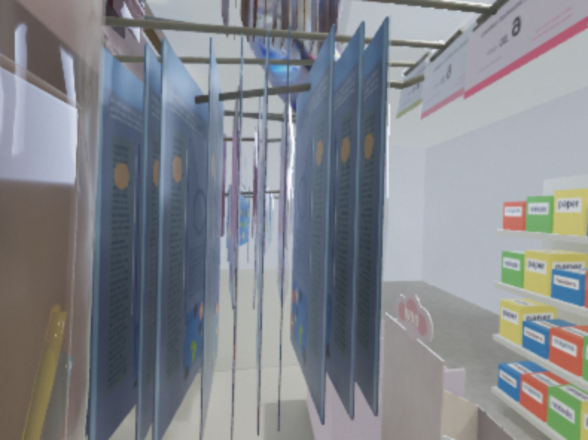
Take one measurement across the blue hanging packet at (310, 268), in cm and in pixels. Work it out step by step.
Real size ≈ 18.8 cm
Edges: (307, 386), (316, 58)
Apparent size = √((316 - 307)² + (386 - 58)²) = 328 px
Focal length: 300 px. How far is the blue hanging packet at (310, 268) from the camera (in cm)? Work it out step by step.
Depth = focal length · real size / apparent size = 300 · 18.8 / 328 = 17.2 cm
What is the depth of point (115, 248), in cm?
14.9
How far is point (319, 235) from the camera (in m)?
0.15
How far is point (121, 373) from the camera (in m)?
0.16
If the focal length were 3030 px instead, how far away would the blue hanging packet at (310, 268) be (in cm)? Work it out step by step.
Depth = focal length · real size / apparent size = 3030 · 18.8 / 328 = 173.7 cm
